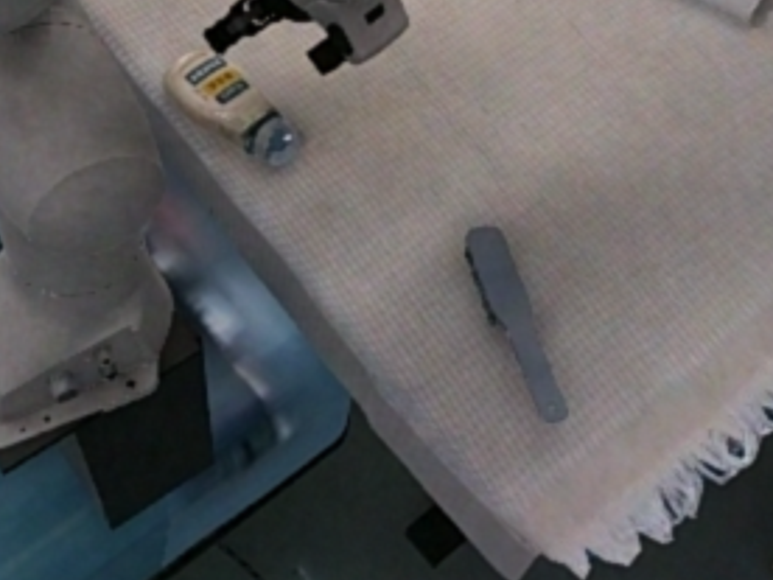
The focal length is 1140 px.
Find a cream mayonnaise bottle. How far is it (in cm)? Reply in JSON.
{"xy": [225, 105], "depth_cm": 112.1}
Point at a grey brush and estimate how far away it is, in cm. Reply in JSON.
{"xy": [502, 275], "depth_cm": 106.2}
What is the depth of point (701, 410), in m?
1.040
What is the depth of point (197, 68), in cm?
114.1
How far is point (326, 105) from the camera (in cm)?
118.5
